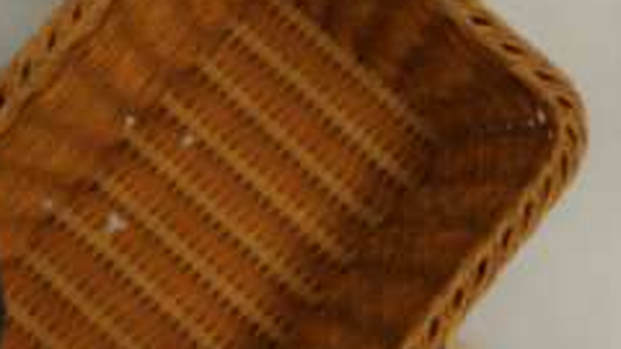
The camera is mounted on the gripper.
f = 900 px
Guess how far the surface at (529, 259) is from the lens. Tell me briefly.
The camera is 43.2 cm from the surface at (529, 259).
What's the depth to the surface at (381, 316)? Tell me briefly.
37.1 cm from the camera.
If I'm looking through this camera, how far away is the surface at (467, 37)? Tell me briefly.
Maybe 34.9 cm.
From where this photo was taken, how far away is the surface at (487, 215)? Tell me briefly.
35.5 cm from the camera.
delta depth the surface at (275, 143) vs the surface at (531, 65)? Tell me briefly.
The surface at (275, 143) sits 7.2 cm further back.
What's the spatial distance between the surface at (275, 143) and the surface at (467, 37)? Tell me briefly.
Close to 10.9 cm.
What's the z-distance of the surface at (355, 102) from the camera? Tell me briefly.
It's roughly 41.7 cm from the lens.
